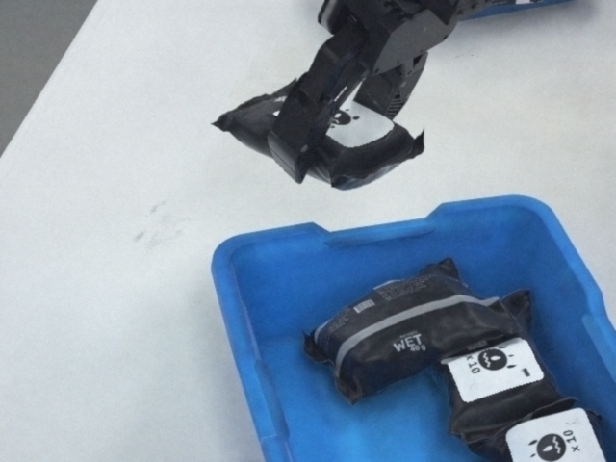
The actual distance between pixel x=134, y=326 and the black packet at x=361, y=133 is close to 22 centimeters.
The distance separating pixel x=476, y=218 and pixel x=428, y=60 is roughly 34 centimeters.
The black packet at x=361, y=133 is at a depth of 127 centimeters.
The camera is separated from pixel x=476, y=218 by 132 centimeters.
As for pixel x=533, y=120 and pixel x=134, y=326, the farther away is pixel x=533, y=120.
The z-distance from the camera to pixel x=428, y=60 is 163 centimeters.
